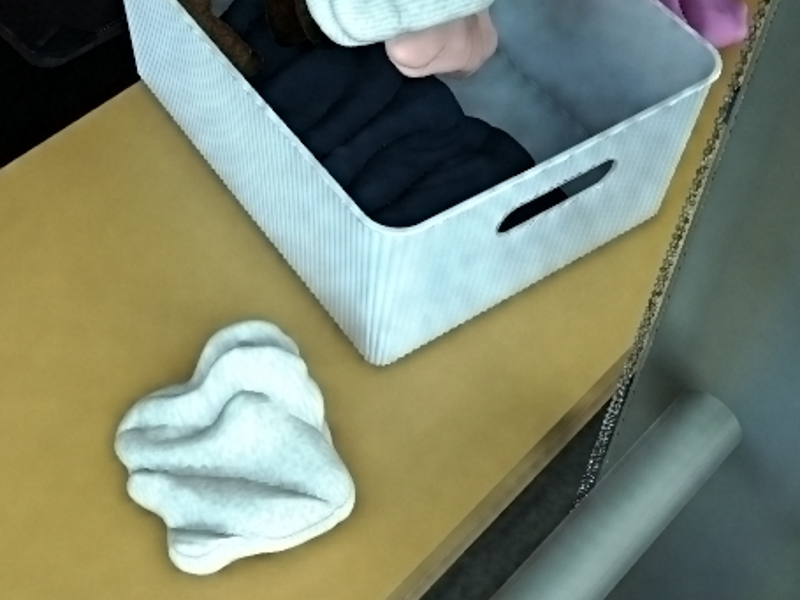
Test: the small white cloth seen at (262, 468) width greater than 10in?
no
